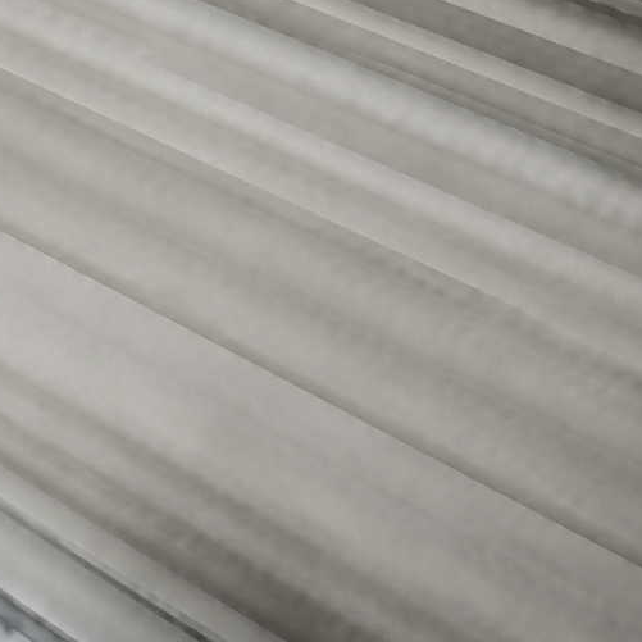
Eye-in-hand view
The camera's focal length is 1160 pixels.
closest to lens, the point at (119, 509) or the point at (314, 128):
the point at (314, 128)
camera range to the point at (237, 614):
154 mm
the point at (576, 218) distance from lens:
123 mm
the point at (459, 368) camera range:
134 mm
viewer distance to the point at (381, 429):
141 mm
